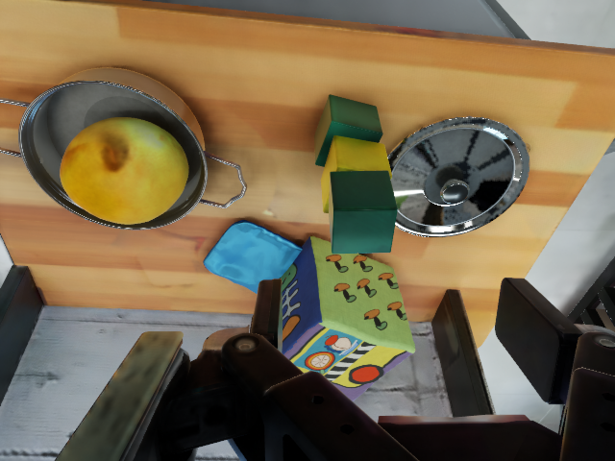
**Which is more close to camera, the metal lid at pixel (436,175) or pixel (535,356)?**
Pixel (535,356).

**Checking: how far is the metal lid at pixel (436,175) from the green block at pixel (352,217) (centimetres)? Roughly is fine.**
11 cm.

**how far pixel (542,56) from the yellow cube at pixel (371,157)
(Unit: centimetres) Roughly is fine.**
11 cm.

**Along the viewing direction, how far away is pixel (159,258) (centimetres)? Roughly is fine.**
36 cm.

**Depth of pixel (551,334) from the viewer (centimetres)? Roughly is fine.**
13 cm.

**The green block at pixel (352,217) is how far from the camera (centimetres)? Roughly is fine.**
22 cm.

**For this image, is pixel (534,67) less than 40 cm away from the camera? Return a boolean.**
True

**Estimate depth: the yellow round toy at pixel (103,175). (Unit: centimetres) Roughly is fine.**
24 cm.

